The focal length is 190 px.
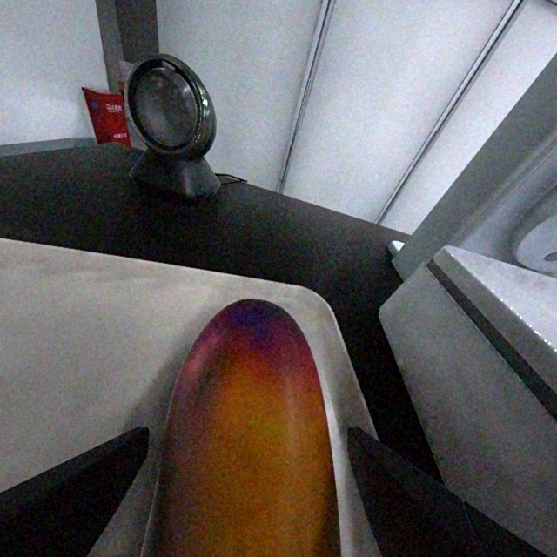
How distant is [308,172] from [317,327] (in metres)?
1.792

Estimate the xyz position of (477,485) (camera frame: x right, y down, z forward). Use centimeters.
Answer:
(8.5, 8.8, 8.3)

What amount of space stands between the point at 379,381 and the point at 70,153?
0.503 m

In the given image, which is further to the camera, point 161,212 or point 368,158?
point 368,158

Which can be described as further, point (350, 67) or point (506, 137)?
point (350, 67)

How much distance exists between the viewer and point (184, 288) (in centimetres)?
16.3

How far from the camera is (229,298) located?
0.168 metres

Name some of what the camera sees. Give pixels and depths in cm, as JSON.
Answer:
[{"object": "mango", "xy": [274, 423], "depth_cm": 6.0}, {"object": "black barcode scanner", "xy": [173, 94], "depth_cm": 21.2}]

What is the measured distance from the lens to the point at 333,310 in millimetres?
196

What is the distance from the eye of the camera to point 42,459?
0.263ft

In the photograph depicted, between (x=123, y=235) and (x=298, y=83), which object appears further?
(x=298, y=83)

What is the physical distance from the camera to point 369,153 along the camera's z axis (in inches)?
60.90

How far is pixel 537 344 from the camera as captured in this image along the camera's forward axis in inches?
3.10

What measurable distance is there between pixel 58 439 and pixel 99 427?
0.014 metres

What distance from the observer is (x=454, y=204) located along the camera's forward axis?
231 mm

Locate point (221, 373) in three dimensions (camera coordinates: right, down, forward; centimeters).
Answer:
(-2.1, 3.5, 7.1)

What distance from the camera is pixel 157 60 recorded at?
0.199 metres

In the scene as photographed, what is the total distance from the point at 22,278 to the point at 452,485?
277 millimetres
